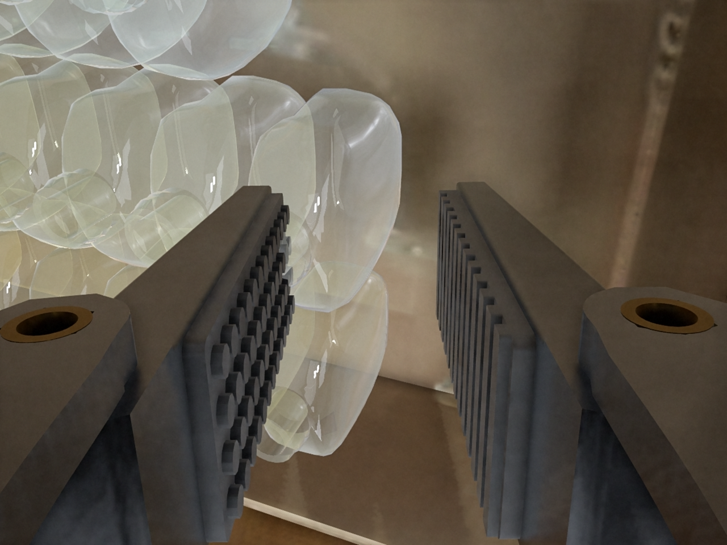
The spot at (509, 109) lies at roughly 124 mm from the camera.
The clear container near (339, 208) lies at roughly 108 mm from the camera.
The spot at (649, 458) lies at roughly 34 mm from the camera.
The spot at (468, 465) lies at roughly 144 mm from the camera.
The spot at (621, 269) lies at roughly 132 mm from the camera.
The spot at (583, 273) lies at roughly 66 mm from the camera.
